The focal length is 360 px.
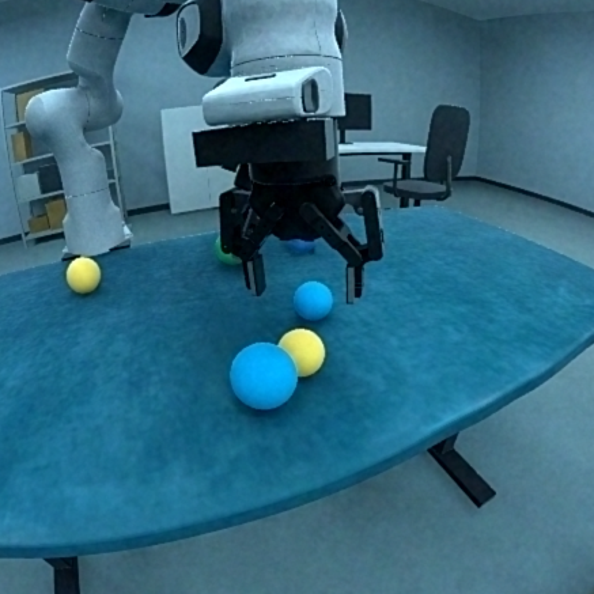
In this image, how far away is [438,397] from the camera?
338 millimetres

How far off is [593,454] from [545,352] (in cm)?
105.7

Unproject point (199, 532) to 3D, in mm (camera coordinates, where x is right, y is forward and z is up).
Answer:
(-76, 236, -185)

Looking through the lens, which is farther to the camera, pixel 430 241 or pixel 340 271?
pixel 430 241

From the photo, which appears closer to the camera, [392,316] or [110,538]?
[110,538]

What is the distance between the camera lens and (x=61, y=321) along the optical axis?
0.482 meters

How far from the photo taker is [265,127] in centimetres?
20.3

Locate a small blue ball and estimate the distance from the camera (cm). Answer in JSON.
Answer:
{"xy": [316, 299], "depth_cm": 44.9}

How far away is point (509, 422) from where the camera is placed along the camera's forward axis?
1142 mm

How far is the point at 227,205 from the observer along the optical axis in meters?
0.309

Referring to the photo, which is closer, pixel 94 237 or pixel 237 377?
pixel 237 377

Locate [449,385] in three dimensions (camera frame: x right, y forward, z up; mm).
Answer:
(160, 353, -94)

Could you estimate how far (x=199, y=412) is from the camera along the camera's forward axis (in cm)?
33.2

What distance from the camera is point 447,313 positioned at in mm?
481

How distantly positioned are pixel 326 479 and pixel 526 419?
126.0 cm

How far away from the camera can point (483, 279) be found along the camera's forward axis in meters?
0.574

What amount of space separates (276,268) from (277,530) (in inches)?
28.81

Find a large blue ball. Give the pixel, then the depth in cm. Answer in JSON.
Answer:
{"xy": [272, 374], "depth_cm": 30.6}

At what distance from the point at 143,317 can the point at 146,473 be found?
0.905 feet
